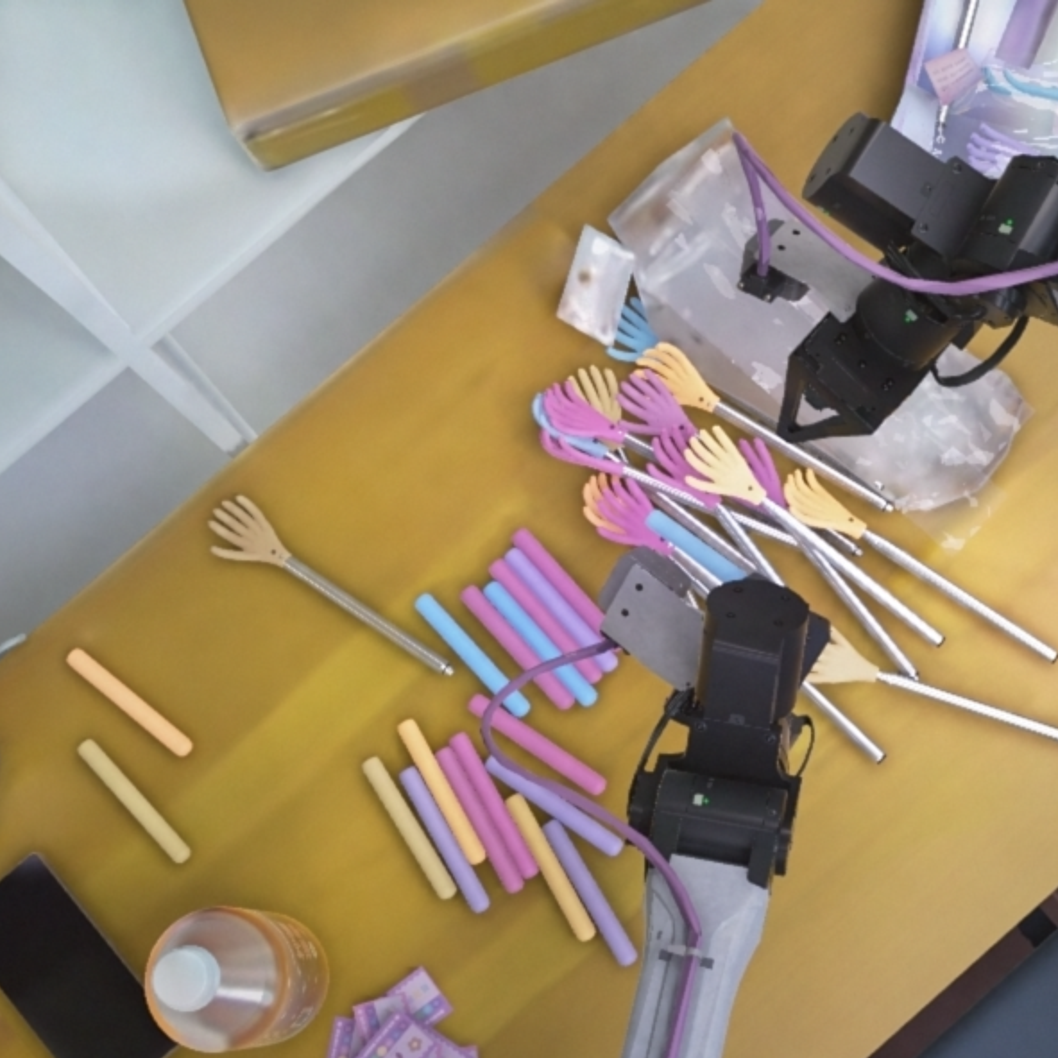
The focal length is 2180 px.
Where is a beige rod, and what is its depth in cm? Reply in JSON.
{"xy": [153, 824], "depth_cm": 147.6}
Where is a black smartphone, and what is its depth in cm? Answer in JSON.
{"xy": [47, 981], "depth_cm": 146.6}
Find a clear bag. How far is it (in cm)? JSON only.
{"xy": [974, 494], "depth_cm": 147.1}
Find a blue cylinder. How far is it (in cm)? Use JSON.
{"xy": [656, 523], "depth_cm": 139.2}
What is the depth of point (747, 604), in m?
1.181
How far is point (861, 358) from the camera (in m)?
1.261
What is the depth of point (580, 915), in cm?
144.4
